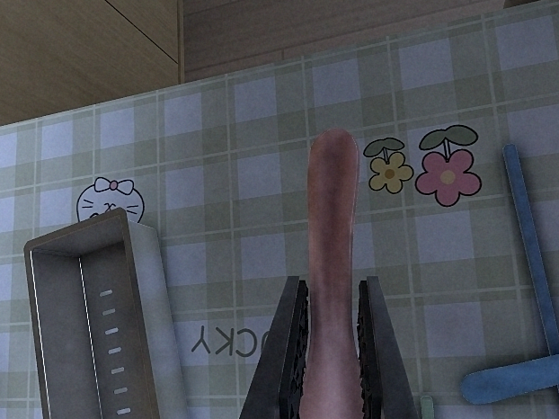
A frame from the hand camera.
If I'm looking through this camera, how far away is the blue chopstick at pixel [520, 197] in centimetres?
About 24.3 cm from the camera.
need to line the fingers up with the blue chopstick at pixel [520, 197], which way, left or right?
I'm going with right.
